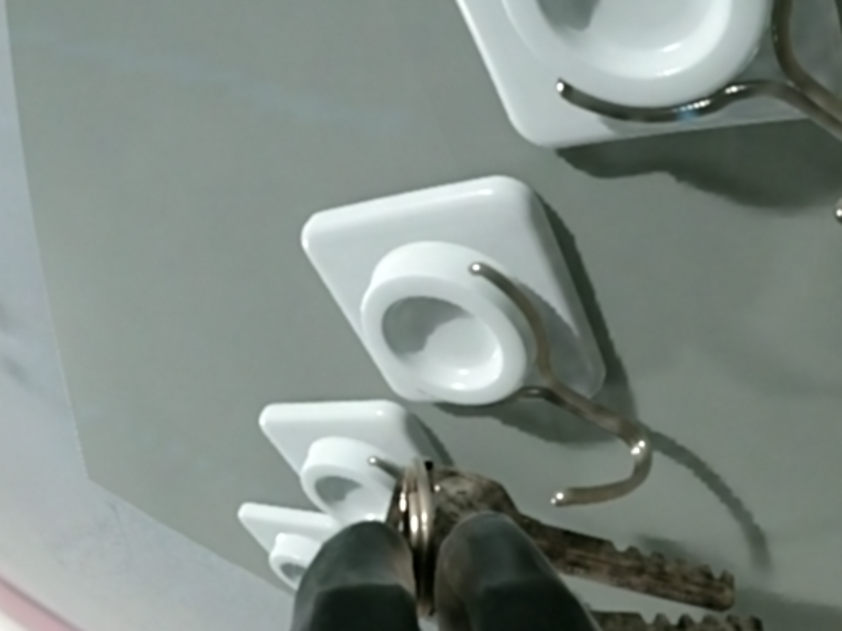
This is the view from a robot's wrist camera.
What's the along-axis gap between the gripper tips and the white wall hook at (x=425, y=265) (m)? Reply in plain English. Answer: In the pointing direction, the distance still to close between the jaws and the white wall hook at (x=425, y=265) is 0.022 m.
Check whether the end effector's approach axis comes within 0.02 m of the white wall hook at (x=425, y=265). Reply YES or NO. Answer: NO
